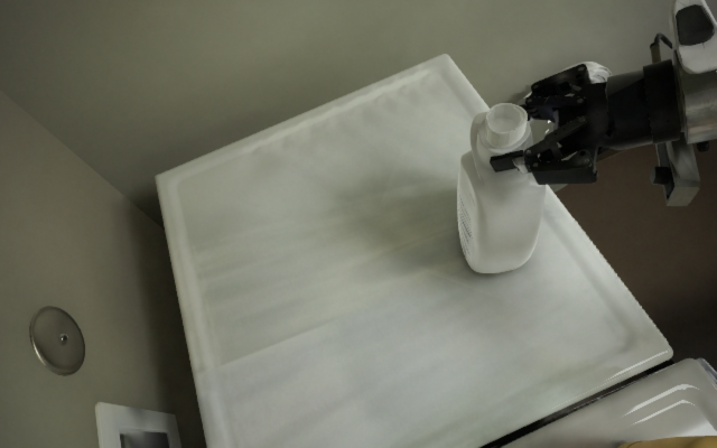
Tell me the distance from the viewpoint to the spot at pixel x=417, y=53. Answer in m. Approximately 1.119 m.
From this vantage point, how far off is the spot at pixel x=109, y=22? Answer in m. Approximately 0.788 m.
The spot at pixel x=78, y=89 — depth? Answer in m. Approximately 0.862 m.
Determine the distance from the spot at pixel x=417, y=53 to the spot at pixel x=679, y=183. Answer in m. Approximately 0.796 m.
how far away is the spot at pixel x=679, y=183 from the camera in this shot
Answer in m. Approximately 0.444 m.
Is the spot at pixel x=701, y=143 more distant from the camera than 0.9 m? No.
